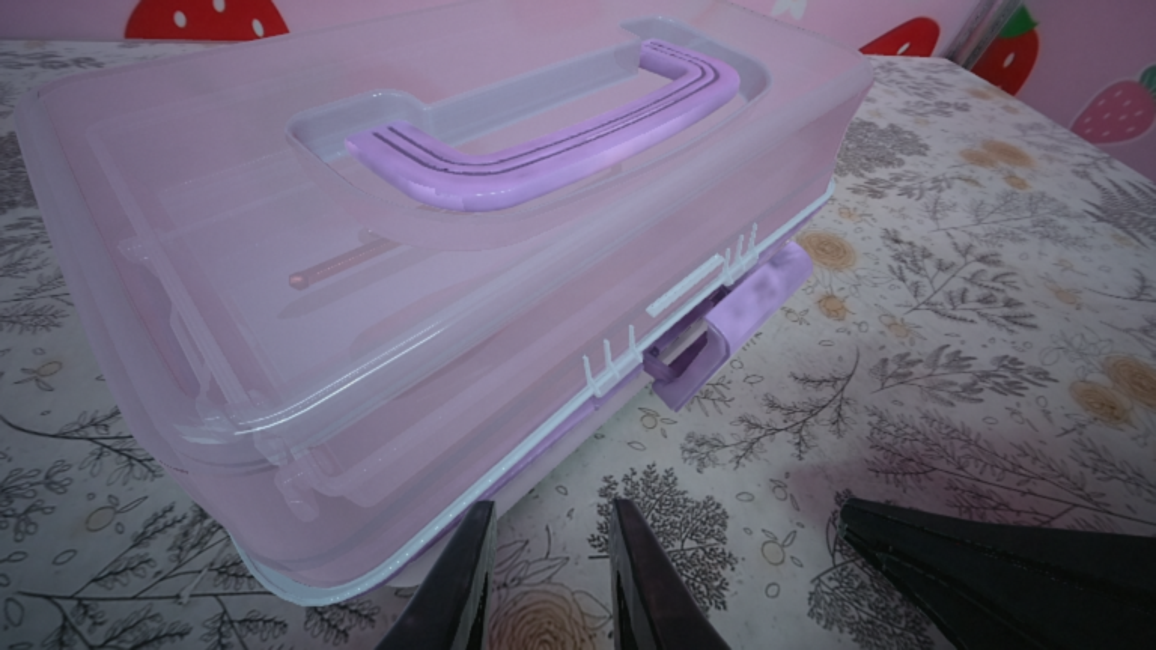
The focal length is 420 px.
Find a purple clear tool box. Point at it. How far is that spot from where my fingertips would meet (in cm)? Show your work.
Where the fingertips would meet: pixel (555, 525), depth ≈ 9.6 cm
Purple clear tool box: pixel (374, 261), depth ≈ 7.7 cm
Forward = object depth - fingertip depth = 7.7 - 9.6 = -1.9 cm
Right of the fingertips ≈ -3.2 cm
Down from the fingertips ≈ -5.7 cm
Total distance = √(forward² + right² + down²) = √((-1.9)² + (-3.2)² + (-5.7)²) = 6.8 cm
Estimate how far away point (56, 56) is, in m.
0.37
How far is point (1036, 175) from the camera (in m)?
0.38
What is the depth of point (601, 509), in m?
0.18
